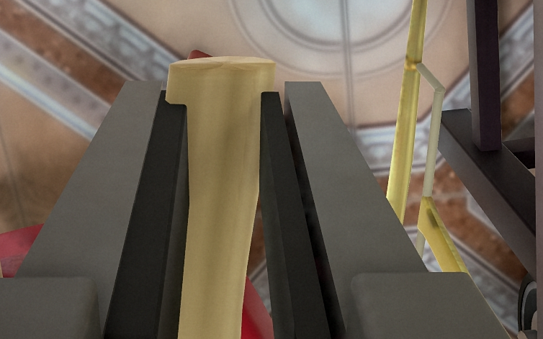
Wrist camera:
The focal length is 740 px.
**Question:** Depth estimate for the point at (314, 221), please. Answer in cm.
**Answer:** 5.7 centimeters

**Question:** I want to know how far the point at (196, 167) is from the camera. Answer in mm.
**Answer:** 82 millimeters

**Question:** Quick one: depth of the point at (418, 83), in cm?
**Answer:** 29.6 centimeters

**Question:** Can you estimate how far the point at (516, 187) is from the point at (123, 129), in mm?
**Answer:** 457 millimeters

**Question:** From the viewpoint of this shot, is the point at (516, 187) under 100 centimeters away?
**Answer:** yes

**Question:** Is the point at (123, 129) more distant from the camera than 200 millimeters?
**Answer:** no

